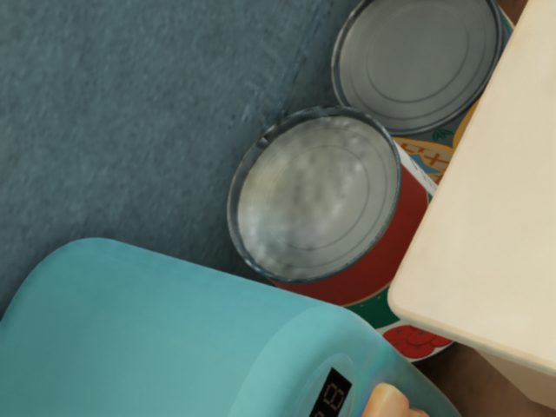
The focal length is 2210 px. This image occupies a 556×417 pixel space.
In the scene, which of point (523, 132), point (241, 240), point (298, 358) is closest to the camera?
point (298, 358)

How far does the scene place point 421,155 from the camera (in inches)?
30.09

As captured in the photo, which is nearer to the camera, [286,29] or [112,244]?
[112,244]

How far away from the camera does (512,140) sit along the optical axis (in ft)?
2.21

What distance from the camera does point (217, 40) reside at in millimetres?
743

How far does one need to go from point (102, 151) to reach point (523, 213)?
0.460 feet

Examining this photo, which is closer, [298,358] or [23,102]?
[298,358]

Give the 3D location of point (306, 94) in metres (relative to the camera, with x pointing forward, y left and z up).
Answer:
(0.793, -0.010, 0.041)

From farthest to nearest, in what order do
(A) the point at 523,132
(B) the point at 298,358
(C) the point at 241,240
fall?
(C) the point at 241,240
(A) the point at 523,132
(B) the point at 298,358

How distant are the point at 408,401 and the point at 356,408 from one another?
3.0cm

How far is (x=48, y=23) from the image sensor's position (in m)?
0.67

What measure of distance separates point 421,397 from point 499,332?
4.8 cm

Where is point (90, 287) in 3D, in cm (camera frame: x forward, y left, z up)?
(66.6, 5.6, -2.4)

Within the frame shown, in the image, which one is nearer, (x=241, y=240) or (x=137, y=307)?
(x=137, y=307)

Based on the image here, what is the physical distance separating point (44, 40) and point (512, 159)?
0.482 feet

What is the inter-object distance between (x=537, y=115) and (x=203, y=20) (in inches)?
4.94

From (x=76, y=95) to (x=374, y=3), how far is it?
13.5 centimetres

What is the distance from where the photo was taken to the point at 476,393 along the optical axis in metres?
0.76

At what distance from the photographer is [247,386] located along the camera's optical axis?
0.62 m

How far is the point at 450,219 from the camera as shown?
0.67 m

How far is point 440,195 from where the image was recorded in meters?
0.68

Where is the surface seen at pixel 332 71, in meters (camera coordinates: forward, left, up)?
(0.774, -0.019, 0.048)

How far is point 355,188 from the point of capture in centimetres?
72.1
